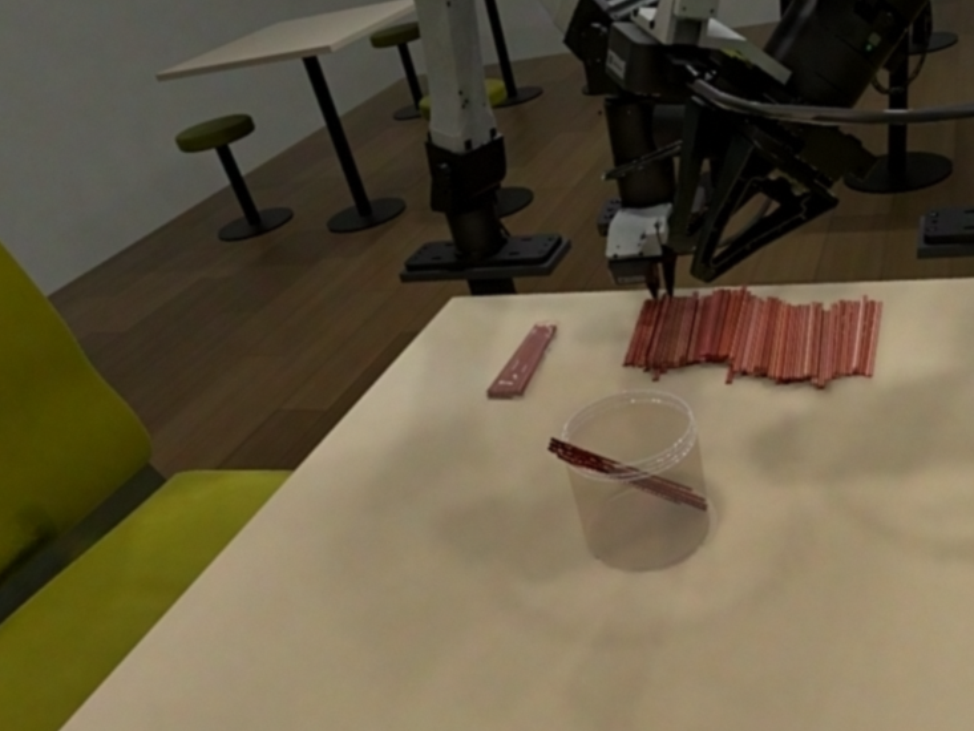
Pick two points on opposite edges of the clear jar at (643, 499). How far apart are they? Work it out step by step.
Physical span ≈ 12.5 cm
Edge pixels: (619, 392), (658, 565)
Span in pixels = √((658 - 619)² + (565 - 392)²) = 177 px
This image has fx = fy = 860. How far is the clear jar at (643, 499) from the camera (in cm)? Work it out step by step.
Distance = focal length · physical span / span in pixels = 860 · 12.5 / 177 = 60.7 cm
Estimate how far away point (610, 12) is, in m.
0.719
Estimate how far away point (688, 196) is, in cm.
49.2
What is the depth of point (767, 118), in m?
0.442
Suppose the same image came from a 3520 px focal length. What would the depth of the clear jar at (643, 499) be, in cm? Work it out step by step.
Distance = focal length · physical span / span in pixels = 3520 · 12.5 / 177 = 248.6 cm
